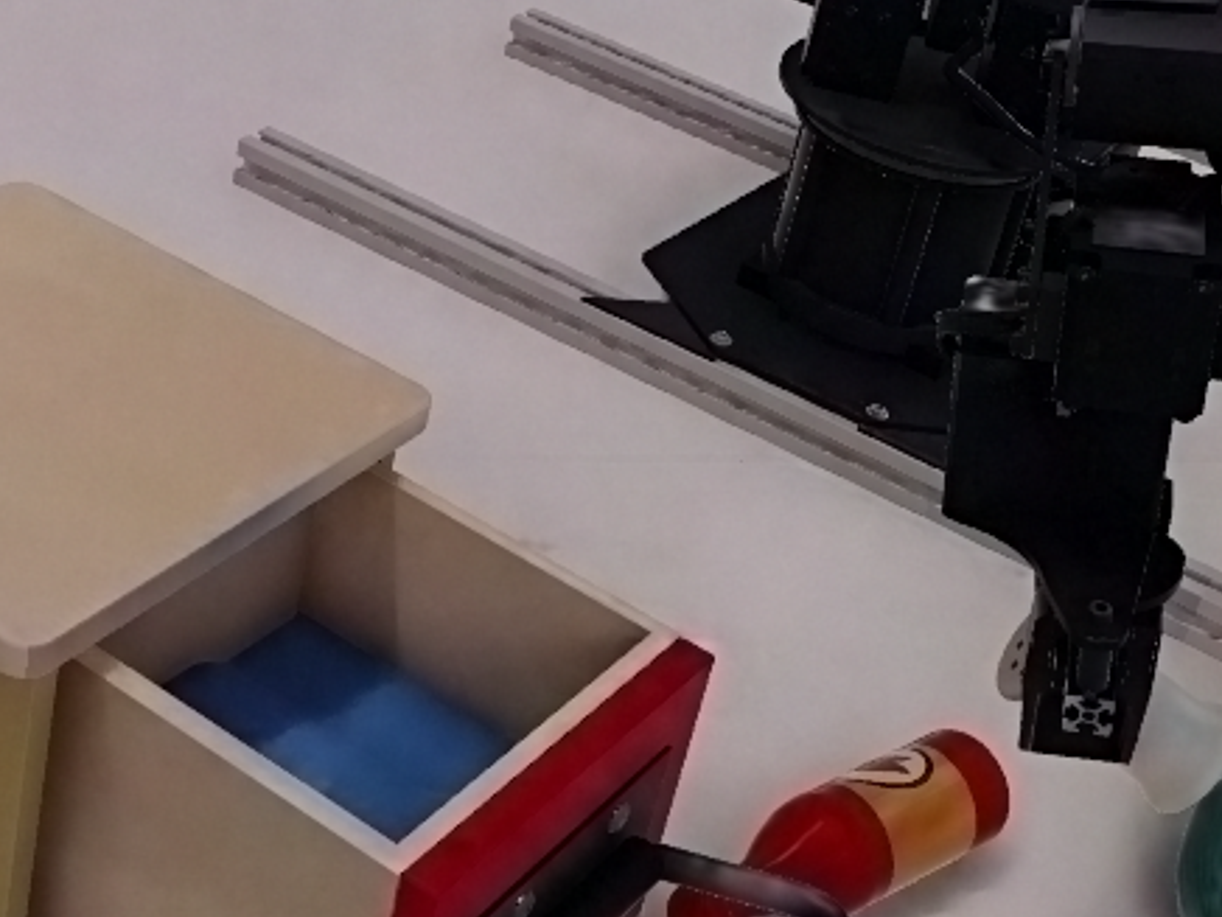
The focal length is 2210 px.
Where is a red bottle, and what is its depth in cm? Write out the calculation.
Location: (878, 825)
Edges: (847, 771), (907, 885)
Size in the image = sqrt((907 - 847)**2 + (885 - 771)**2) = 129 px
Actual size ~ 3.3 cm
Distance from the camera = focal length * actual size / size in the image = 2210 * 3.3 / 129 = 56.5 cm
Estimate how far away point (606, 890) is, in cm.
51.0
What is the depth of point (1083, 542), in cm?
47.6
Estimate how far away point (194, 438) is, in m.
0.54
